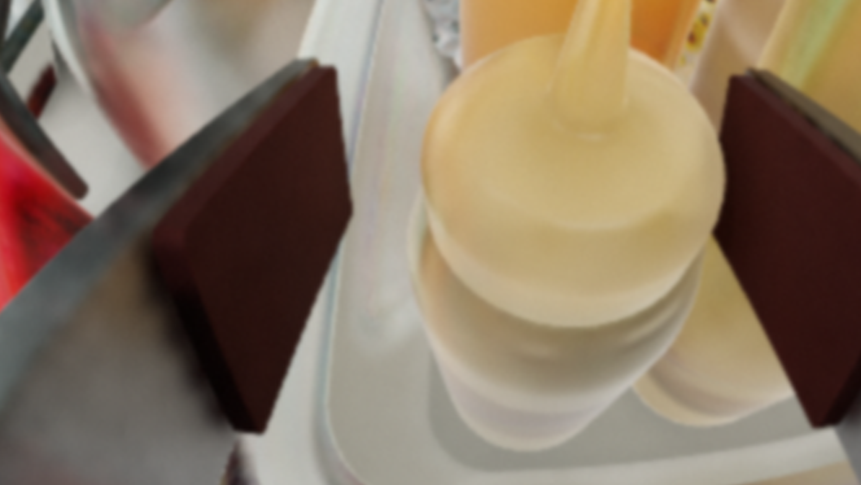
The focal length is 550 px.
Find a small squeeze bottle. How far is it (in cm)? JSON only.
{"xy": [496, 354], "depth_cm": 7.7}
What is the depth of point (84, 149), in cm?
24.2
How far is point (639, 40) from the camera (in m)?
0.136
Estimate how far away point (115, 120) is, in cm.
16.4
